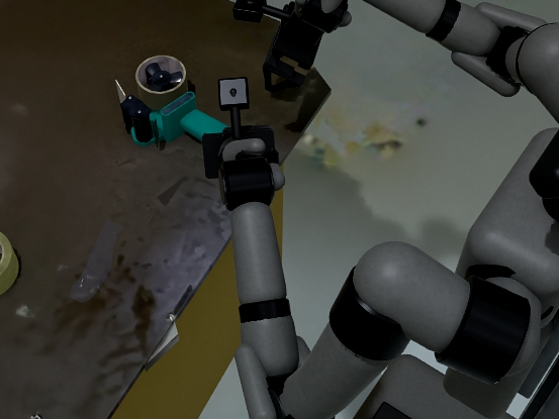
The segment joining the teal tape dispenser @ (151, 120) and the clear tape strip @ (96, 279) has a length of thirty-one centimetres.
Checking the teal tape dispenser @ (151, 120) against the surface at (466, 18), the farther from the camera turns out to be the teal tape dispenser @ (151, 120).
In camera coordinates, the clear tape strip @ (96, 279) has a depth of one hundred forty-four centimetres.
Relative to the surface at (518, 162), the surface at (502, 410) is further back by twenty-two centimetres.
